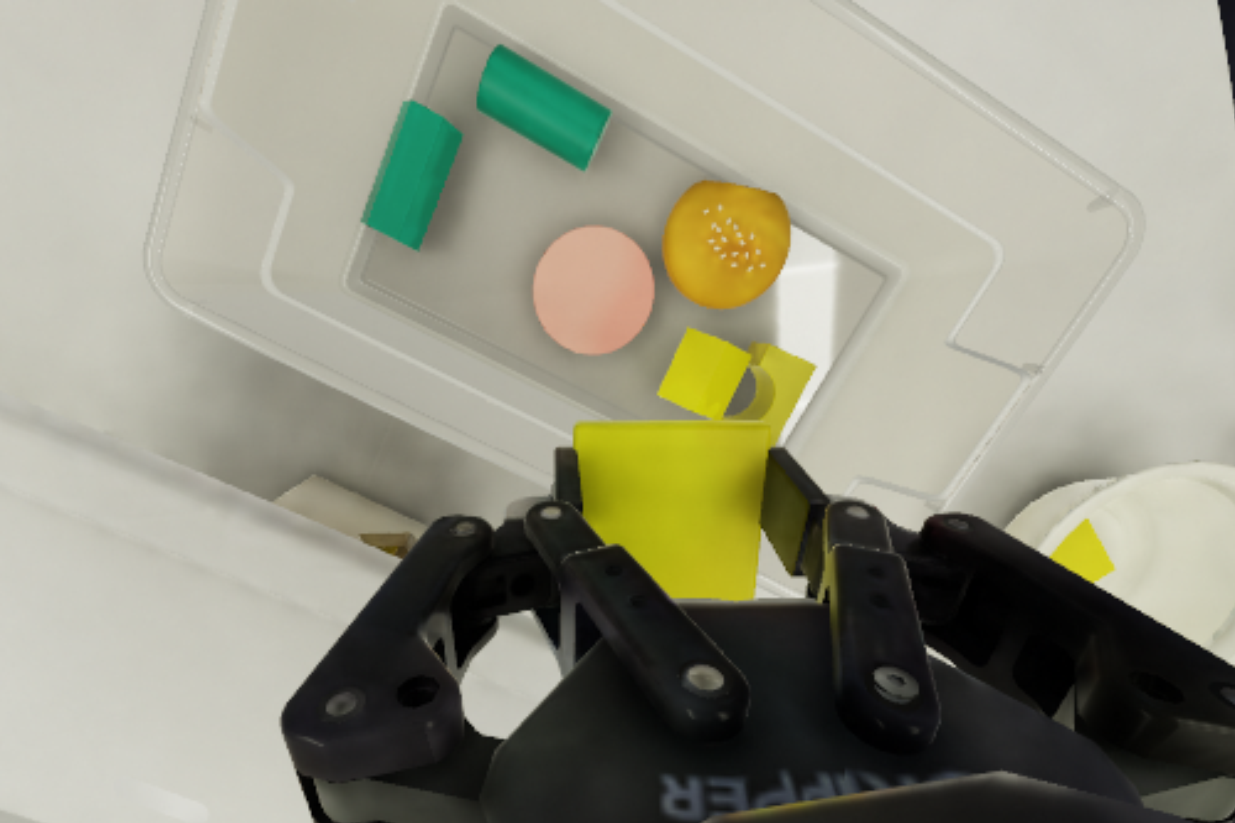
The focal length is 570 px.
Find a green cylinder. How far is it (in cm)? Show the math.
Position in the image: (576, 129)
Opposite edges: (481, 73), (600, 141)
Size in pixels = √((600 - 481)² + (141 - 73)²) = 137 px
True size ≈ 6.2 cm
Depth = focal length · true size / size in pixels = 570 · 6.2 / 137 = 25.8 cm
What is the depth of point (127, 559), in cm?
20.9
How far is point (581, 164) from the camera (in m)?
0.280
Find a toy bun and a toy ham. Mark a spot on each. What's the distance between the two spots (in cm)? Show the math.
Toy bun: at (715, 231), depth ≈ 29.0 cm
Toy ham: at (584, 270), depth ≈ 30.3 cm
Difference across the image ≈ 6.8 cm
Depth difference = 30.3 - 29.0 = 1.3 cm
Total distance = √(difference across the image² + depth difference²) = √(6.8² + 1.3²) = 6.9 cm
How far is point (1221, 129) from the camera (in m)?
0.302
